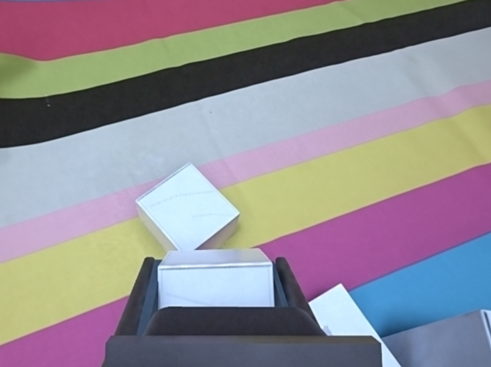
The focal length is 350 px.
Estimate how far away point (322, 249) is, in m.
0.21
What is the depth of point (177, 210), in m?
0.19
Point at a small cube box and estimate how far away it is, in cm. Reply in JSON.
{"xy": [200, 208], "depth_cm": 19.1}
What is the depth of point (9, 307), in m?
0.19
